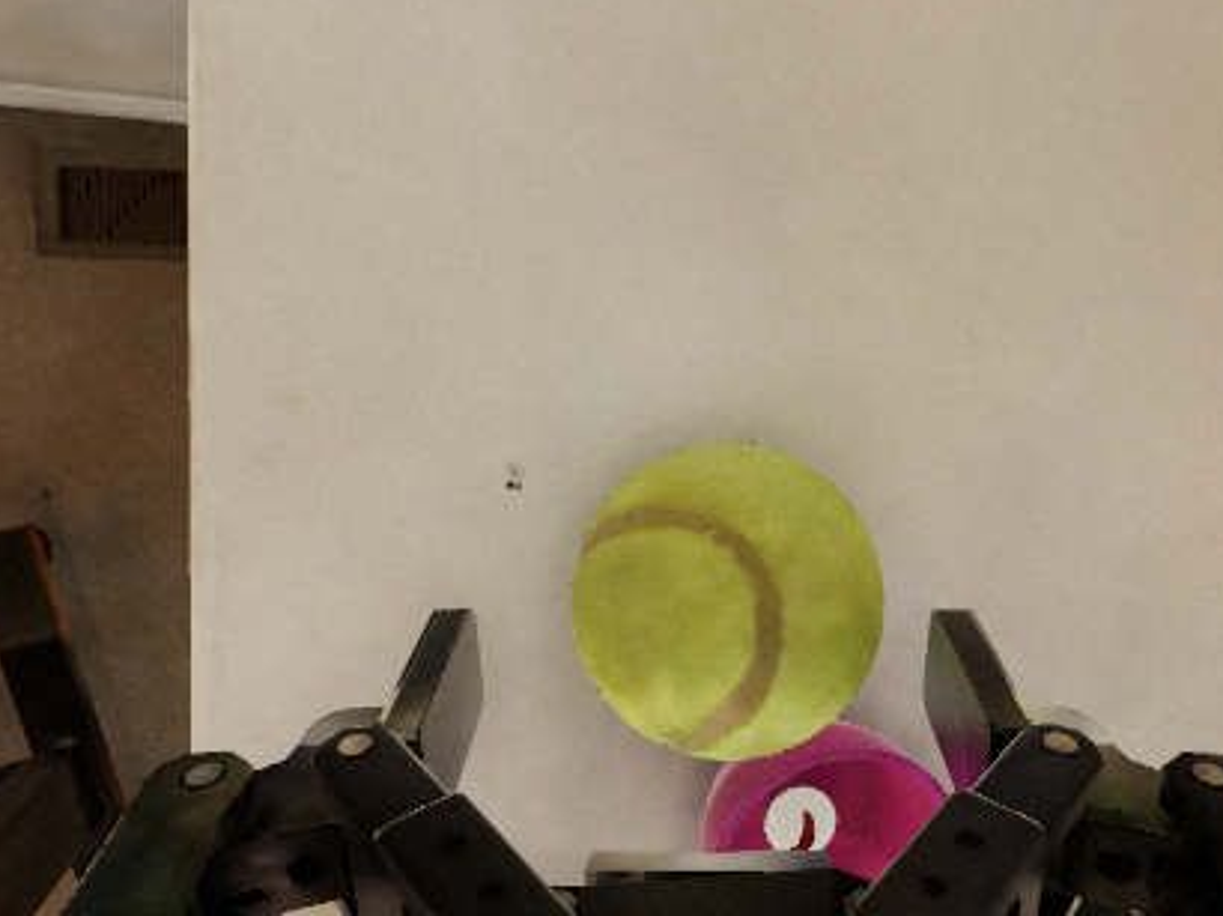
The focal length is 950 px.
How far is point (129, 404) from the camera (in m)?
1.176
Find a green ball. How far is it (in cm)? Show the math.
Position in the image: (783, 616)
Edge pixels: (614, 486), (841, 713)
Size in the image = sqrt((841 - 614)^2 + (713 - 486)^2) = 321 px
Physical size ≈ 6.0 cm
Depth = focal length * physical size / size in the image = 950 * 6.0 / 321 = 17.8 cm
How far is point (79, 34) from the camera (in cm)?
82.9
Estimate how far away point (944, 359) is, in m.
0.229
